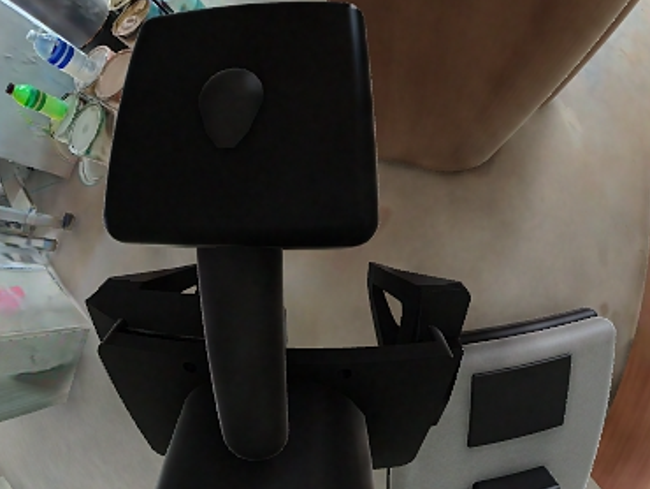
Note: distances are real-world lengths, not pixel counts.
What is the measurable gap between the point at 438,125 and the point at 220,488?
50.9 centimetres

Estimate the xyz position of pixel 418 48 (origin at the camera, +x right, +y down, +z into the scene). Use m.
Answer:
(0.102, -0.202, 0.280)

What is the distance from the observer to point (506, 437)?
443 mm

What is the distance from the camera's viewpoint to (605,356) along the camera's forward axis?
420 mm

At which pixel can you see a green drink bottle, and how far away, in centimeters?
[30, 95], 53.0 centimeters

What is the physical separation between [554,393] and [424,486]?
0.29m

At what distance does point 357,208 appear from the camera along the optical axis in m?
0.04

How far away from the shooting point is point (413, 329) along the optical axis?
4.29 inches

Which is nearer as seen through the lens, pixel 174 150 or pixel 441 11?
pixel 174 150

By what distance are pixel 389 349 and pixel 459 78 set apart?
1.135 ft

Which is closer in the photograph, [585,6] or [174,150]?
[174,150]

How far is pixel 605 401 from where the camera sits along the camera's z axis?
1.353 feet

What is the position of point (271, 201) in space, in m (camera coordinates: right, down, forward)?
(-0.007, -0.005, 0.040)

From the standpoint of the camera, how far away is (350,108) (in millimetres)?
41

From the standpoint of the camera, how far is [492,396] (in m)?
0.45

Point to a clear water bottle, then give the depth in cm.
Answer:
(48, 46), 48.2 cm

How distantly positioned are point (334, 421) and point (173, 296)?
0.06 meters

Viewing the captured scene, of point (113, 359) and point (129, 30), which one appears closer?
point (113, 359)

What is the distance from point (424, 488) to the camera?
468 mm
